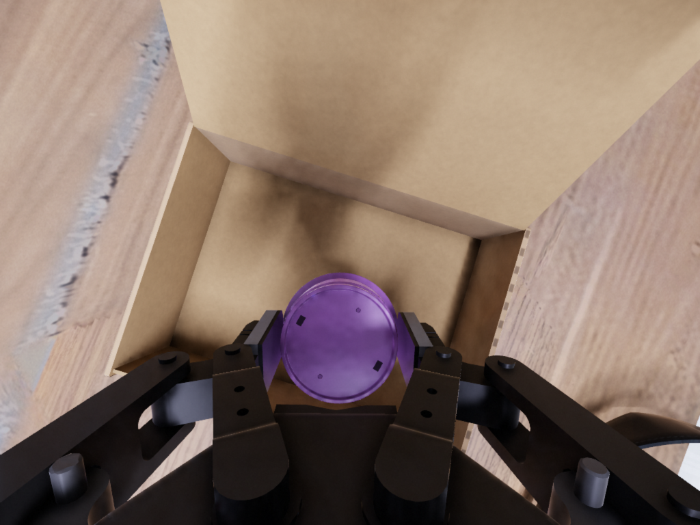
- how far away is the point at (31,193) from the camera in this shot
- 237 mm.
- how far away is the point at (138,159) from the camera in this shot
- 239 mm.
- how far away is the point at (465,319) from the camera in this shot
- 223 mm.
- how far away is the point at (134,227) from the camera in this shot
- 237 mm.
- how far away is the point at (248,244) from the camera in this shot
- 236 mm.
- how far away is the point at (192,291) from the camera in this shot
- 234 mm.
